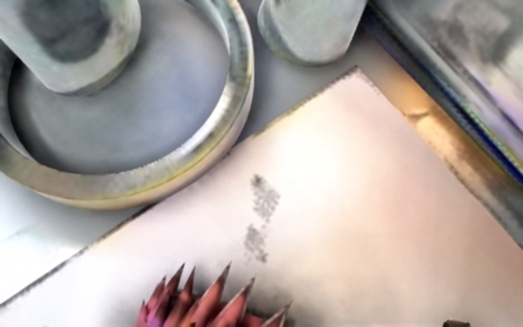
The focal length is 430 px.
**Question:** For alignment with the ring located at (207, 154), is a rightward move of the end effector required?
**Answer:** No.

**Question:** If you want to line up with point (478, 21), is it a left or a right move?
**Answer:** Right, I think.

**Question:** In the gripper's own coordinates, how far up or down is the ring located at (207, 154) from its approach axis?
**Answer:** You'd move 0.029 metres up.

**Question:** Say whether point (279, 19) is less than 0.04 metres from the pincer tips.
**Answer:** No.

